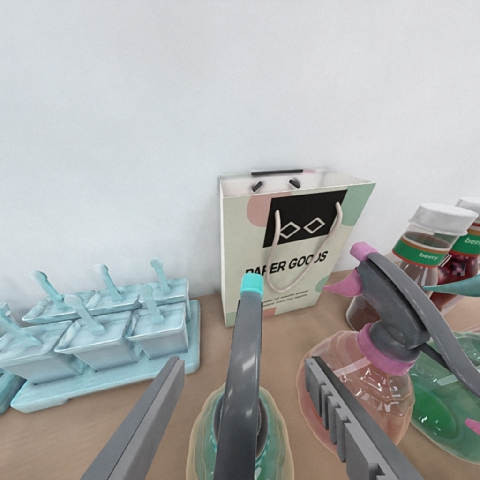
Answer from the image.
> How close are the fingertips to the white paper bag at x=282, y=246, distance-wise? Tell me briefly.
The white paper bag is 5.1 in away.
> Quick one: lateral offset from the jaws to the light blue popsicle mold at x=34, y=401? Tell me briefly.
Roughly 9.0 in to the left.
> Determine the left-right offset of the surface at x=224, y=378 from the fingertips. Tell me briefly.
About 0.9 in to the left.
> Where does the surface at x=50, y=474 sit laterally compared with the fingertips? Tell me briefly.
7.1 in to the left, approximately.
> Should the jaws be shifted right to match up with the surface at x=95, y=97? Reply YES or NO.
NO
